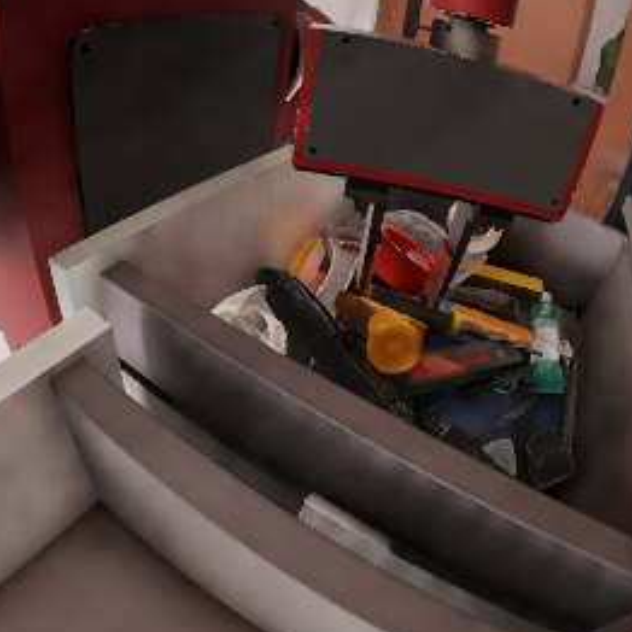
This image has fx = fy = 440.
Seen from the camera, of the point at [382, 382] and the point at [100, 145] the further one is the point at [382, 382].
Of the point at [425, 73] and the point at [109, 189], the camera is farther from the point at [109, 189].
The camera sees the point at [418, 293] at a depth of 368 millimeters.
